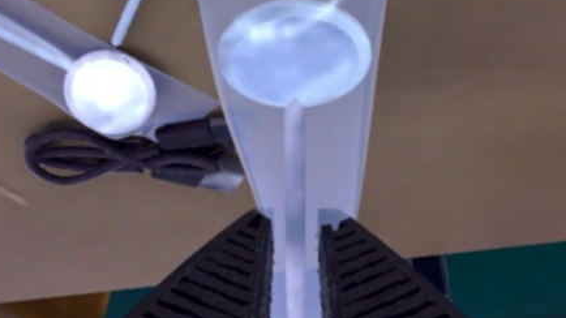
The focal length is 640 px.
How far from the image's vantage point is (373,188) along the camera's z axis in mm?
207

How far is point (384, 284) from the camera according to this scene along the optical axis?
11.0 centimetres

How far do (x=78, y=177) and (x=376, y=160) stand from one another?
8.9 cm

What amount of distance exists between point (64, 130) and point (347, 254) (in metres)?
0.10

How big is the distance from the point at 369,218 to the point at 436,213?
0.075 feet

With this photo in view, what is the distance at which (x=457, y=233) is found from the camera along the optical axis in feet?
0.76

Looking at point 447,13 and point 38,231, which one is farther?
point 38,231

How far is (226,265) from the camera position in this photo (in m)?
0.12

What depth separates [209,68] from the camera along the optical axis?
0.534 ft

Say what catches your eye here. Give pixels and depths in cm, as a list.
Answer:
- black cable (179, 138): 17.6 cm

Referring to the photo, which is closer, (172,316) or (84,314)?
(172,316)

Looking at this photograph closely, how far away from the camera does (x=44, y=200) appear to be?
0.22 meters

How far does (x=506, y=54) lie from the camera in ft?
0.51

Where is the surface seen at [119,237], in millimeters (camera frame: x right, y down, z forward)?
(-60, 29, 237)

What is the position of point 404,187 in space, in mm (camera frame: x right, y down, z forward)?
(39, 9, 207)

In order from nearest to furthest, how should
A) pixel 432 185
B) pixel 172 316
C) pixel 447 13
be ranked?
pixel 172 316
pixel 447 13
pixel 432 185

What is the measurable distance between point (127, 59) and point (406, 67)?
6.9cm

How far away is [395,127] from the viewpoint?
0.594ft
